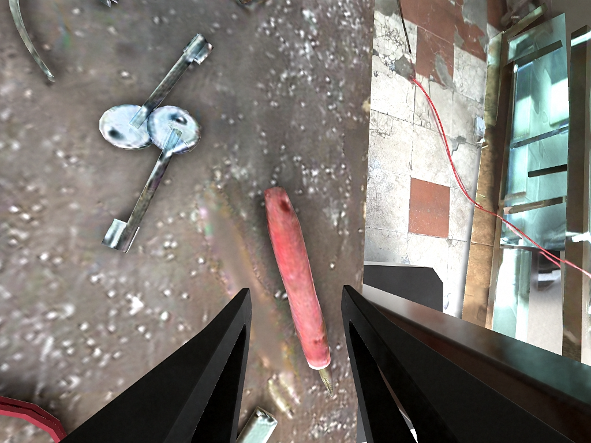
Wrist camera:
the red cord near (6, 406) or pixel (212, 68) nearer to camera The red cord near (6, 406).
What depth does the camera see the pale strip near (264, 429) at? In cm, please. 14.2 centimetres.
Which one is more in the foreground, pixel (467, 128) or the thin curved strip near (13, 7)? The thin curved strip near (13, 7).
